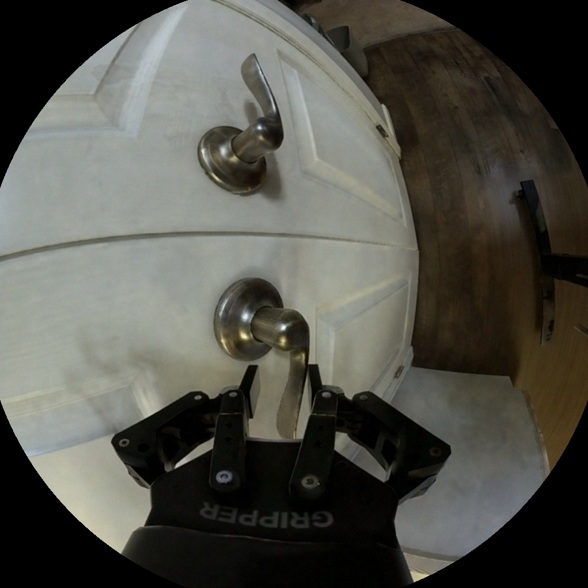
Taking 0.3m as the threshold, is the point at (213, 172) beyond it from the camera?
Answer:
No
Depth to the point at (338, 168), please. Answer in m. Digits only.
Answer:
0.292
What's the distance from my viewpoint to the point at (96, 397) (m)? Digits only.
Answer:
0.085
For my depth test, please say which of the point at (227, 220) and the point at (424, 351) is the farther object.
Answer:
point at (424, 351)
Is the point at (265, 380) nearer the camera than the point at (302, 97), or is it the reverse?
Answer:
point at (265, 380)
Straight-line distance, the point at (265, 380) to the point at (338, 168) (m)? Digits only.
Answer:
0.310
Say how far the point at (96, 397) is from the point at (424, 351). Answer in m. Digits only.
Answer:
1.137
